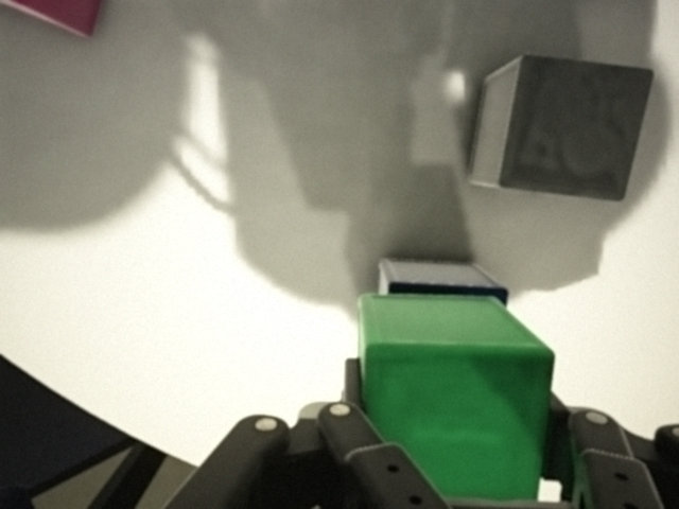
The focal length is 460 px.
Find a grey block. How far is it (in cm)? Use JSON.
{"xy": [578, 132], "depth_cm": 18.5}
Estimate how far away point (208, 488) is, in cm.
9.0
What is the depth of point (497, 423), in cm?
12.9
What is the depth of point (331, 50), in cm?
22.9
